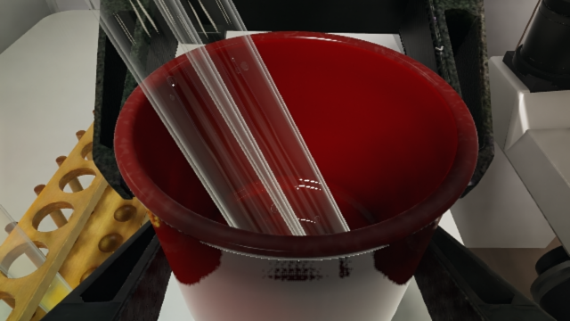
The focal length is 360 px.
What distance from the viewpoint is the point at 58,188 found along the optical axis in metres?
0.230

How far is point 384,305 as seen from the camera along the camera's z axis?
8.6 centimetres

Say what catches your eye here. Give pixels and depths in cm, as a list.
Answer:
- empty test tube (156,45): 7.6 cm

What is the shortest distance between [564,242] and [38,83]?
63.7cm

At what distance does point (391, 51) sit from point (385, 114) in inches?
0.78

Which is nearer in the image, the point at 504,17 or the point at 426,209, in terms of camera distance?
the point at 426,209

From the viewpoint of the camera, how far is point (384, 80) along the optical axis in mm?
110

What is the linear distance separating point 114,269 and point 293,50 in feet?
0.270

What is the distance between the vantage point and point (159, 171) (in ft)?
0.327

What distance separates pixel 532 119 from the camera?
44.7cm

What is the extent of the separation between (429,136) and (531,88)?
0.442 meters

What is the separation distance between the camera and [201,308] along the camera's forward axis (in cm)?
9.1

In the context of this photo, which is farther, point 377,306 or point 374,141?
point 374,141

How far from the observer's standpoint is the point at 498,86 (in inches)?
19.30

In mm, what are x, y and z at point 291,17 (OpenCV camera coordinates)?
(2, -53, 135)

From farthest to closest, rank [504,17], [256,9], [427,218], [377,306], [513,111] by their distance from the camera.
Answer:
1. [504,17]
2. [513,111]
3. [256,9]
4. [377,306]
5. [427,218]

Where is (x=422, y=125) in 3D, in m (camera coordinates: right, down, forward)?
(0.038, -0.010, 0.101)

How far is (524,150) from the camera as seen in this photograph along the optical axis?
1.448ft
